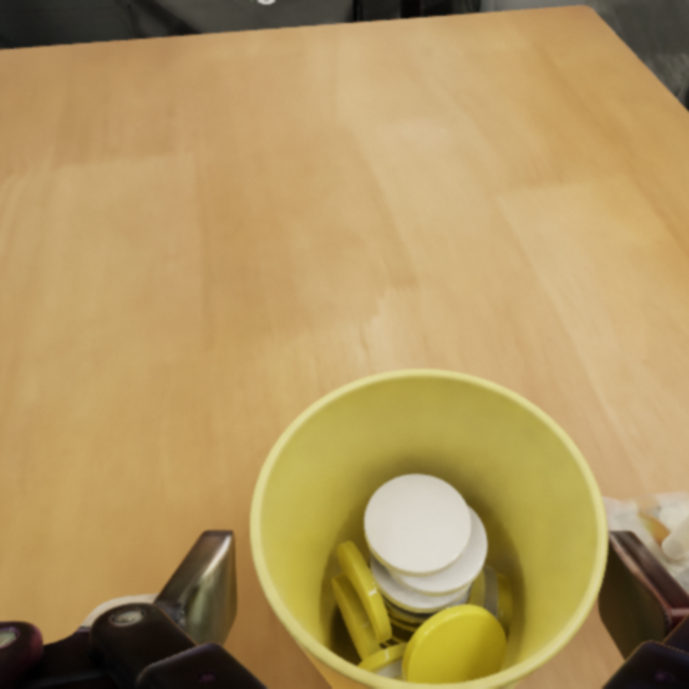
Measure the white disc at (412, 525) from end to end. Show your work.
Real span ≈ 2.8 cm
Edges: (364, 525), (470, 525)
Apparent span = 470 − 364 = 106 px
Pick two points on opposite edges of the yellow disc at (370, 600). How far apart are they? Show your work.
Real span ≈ 2.8 cm
Edges: (342, 544), (389, 638)
Apparent span = √((389 − 342)² + (638 − 544)²) = 105 px
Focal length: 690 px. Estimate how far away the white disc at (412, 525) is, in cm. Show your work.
Distance = focal length × real span / apparent span = 690 × 2.8 / 106 = 18.2 cm
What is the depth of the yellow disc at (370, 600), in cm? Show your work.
Distance = focal length × real span / apparent span = 690 × 2.8 / 105 = 18.4 cm
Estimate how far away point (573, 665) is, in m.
0.209
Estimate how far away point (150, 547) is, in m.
0.231
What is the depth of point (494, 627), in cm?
17.8
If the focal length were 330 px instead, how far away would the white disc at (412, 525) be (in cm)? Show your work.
Distance = focal length × real span / apparent span = 330 × 2.8 / 106 = 8.7 cm
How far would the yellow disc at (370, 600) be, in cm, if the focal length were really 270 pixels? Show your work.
Distance = focal length × real span / apparent span = 270 × 2.8 / 105 = 7.2 cm
